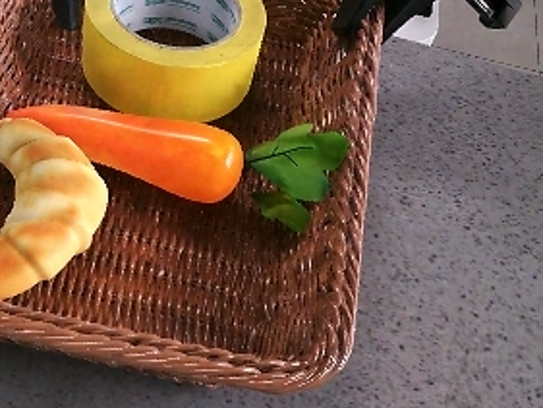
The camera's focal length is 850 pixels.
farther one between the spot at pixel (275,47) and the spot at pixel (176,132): The spot at pixel (275,47)
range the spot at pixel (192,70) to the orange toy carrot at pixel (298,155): 82 mm
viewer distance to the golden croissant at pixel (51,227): 403 mm
